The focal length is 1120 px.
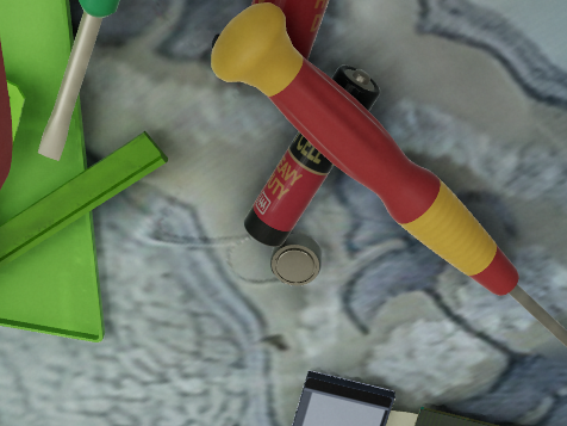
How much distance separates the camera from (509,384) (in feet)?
0.893

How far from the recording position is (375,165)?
0.224 m

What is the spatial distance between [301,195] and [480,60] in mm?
47

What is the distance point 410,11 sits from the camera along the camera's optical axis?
231mm

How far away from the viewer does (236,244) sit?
0.852ft

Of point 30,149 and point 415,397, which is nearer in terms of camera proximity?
point 30,149

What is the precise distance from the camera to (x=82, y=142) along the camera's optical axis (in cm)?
24.8

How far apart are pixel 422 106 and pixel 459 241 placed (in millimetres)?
30

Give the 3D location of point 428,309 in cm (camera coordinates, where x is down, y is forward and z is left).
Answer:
(2.3, 26.4, -3.4)

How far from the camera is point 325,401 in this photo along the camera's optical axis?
0.274 m

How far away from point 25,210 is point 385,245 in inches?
3.15

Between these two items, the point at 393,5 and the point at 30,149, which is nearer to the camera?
the point at 393,5

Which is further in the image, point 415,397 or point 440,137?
point 415,397

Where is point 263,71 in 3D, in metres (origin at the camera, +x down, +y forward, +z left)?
(-0.026, 0.211, 0.003)

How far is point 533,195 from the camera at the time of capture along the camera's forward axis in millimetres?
248

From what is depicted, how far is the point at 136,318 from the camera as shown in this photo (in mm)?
272

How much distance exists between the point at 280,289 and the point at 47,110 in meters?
0.066
